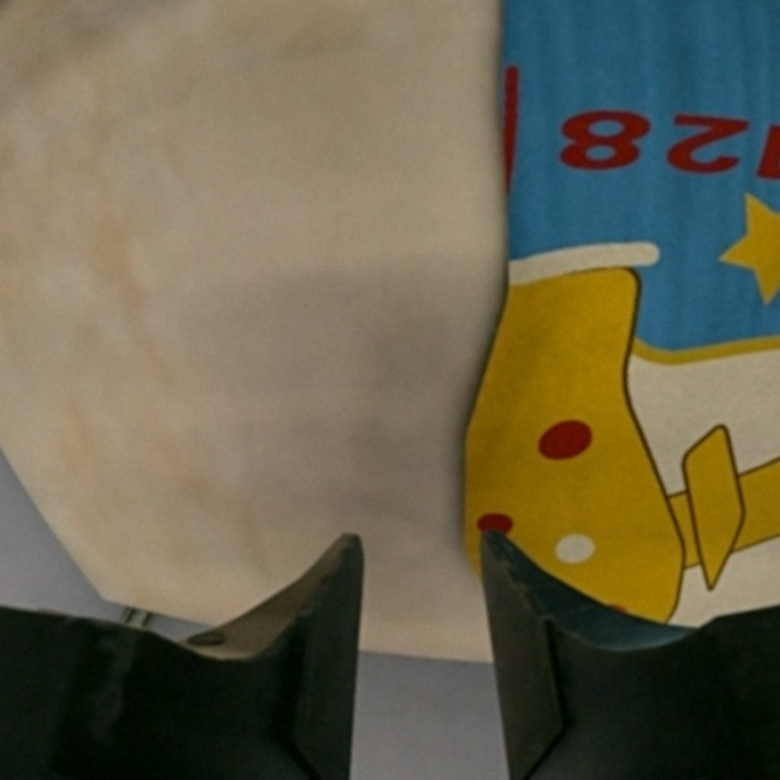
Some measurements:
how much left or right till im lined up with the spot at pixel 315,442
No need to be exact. left: 3 centimetres
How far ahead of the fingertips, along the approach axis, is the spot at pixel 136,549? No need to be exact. 5 centimetres
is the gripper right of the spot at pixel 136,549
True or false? true
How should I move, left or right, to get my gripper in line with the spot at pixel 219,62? left
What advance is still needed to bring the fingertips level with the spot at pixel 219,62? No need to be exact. 6 centimetres
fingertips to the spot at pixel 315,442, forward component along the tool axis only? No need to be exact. 4 centimetres
